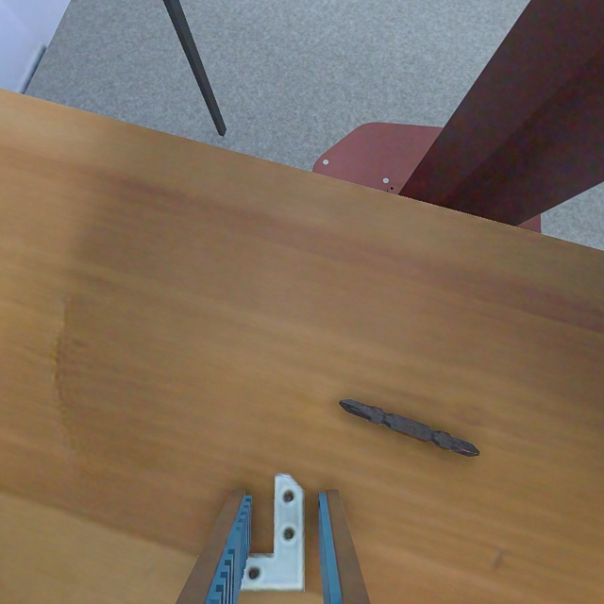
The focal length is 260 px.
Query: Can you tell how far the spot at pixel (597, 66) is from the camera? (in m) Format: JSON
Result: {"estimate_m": 0.172}
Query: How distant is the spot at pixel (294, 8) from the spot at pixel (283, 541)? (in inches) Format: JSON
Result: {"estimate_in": 60.7}
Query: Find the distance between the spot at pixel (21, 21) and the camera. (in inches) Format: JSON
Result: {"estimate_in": 13.2}
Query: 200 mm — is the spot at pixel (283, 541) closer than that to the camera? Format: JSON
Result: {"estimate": true}
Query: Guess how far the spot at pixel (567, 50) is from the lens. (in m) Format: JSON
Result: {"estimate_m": 0.190}
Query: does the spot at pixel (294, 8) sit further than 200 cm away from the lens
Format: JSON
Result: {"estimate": false}
